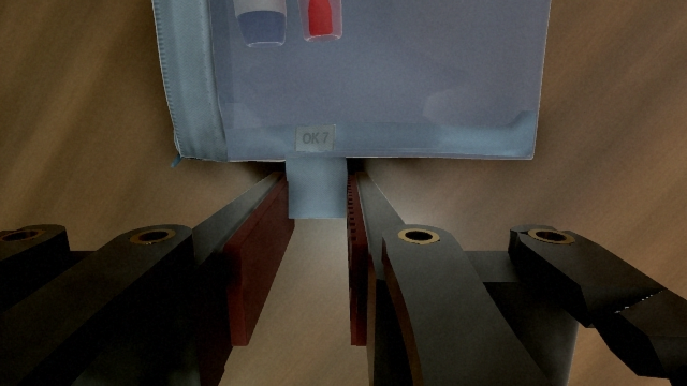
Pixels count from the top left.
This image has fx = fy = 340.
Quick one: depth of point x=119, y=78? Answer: Close to 5.0 inches.
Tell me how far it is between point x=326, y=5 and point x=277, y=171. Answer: approx 2.4 inches
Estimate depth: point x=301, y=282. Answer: About 5.7 inches.
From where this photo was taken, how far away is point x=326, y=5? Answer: It's 4.0 inches away.
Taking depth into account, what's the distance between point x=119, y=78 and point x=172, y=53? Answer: Approximately 1.7 inches.
